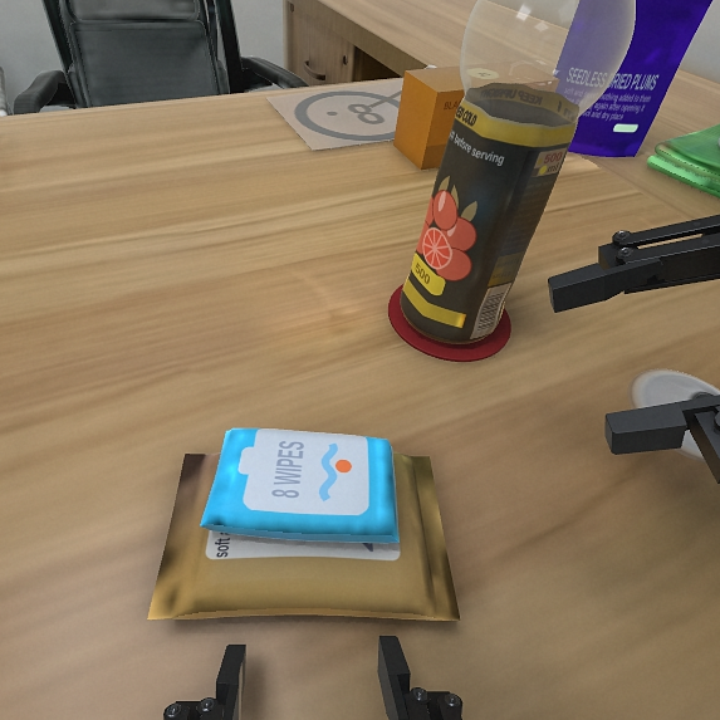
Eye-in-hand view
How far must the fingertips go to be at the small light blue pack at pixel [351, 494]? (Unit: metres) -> ~0.064m.
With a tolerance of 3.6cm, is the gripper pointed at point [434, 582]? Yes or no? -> No.
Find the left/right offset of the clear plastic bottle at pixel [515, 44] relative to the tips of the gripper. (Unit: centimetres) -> 8.6cm right.
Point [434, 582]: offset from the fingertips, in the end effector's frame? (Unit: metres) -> 0.054m right, 0.016m up, 0.024m forward.
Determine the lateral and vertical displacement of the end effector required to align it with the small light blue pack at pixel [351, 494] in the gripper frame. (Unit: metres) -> 0.016m right, 0.059m up.
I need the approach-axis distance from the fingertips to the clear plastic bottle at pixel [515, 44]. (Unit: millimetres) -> ~28mm.
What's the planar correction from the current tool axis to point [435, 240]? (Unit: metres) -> 0.077m right, 0.182m up.
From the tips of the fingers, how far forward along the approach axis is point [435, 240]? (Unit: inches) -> ~4.4in.
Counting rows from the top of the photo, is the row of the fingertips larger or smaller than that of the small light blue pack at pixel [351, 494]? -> Larger.
